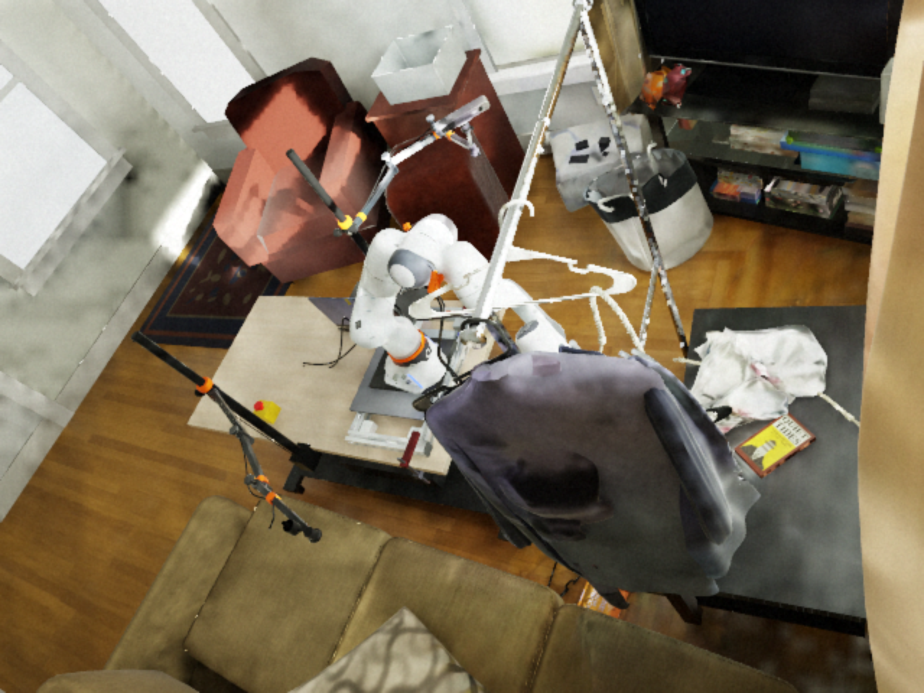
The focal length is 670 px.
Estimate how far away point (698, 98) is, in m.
2.642
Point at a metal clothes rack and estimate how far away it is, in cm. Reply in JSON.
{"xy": [552, 97], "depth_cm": 117.6}
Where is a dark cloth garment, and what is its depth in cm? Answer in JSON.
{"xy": [672, 484], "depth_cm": 121.4}
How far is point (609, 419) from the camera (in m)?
1.062
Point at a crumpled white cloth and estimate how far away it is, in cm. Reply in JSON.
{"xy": [767, 358], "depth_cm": 195.3}
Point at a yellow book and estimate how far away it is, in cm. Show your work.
Pixel: (784, 429)
Edge pixels: (746, 464), (802, 424)
Span in the image = sqrt((802 - 746)^2 + (464 - 424)^2) = 69 px
True span: about 18.8 cm
Depth = focal length * true span / span in the image = 670 * 18.8 / 69 = 182.6 cm
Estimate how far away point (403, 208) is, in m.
3.080
